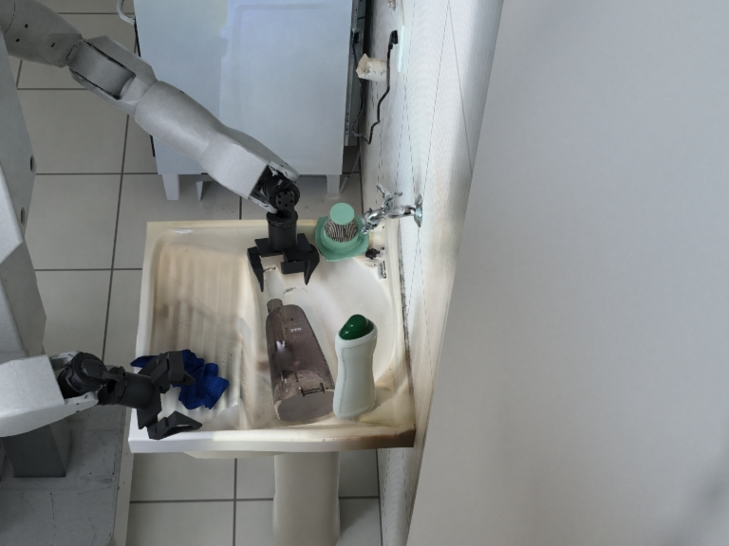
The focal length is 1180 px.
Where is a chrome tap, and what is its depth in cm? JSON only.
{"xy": [372, 219], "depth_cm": 203.4}
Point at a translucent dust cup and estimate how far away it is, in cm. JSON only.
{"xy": [304, 385], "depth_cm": 231.6}
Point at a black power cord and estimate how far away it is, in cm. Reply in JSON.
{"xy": [393, 39], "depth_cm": 234.1}
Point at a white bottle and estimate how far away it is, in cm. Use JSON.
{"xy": [347, 404], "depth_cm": 213.9}
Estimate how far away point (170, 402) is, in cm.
221.3
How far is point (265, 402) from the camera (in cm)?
240.6
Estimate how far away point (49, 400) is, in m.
1.82
